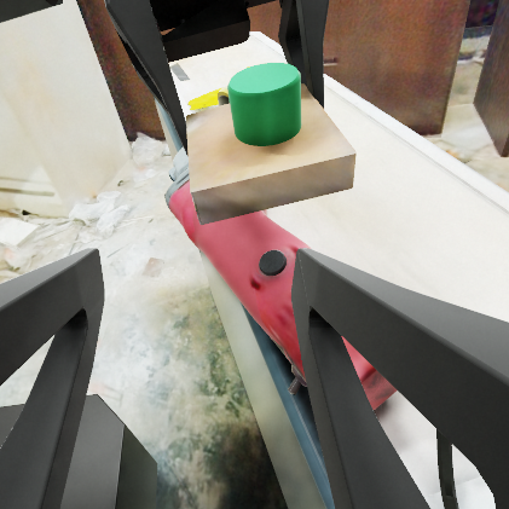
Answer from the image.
Give the 3D distance separating the crumpled white wrappings at (77,215) and the green cylinder at (262,109). Don't use digits.

One thousand four hundred eighty-one millimetres

Edge to edge, how wide is the green cylinder? Don't use digits.

Twenty-nine millimetres

What's the distance from my viewpoint to the green cylinder? Don't use digits.

One hundred fifty-three millimetres

Depth-wise, which is further back, the crumpled white wrappings at (77,215) or the wooden block?

The crumpled white wrappings

